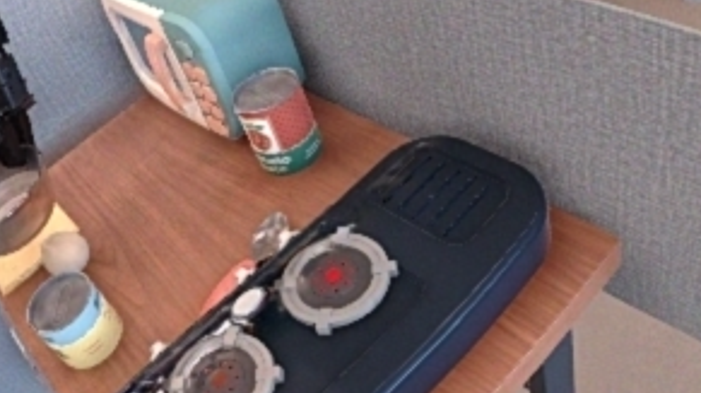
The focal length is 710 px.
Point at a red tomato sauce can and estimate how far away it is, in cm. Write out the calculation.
Location: (287, 128)
Edges: (255, 149), (313, 120)
Size in the image = √((313 − 255)² + (149 − 120)²) = 65 px
Actual size ≈ 6.1 cm
Distance = focal length × actual size ÷ size in the image = 710 × 6.1 ÷ 65 = 66.6 cm
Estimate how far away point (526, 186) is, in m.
0.53
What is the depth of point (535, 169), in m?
0.57
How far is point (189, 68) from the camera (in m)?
0.68
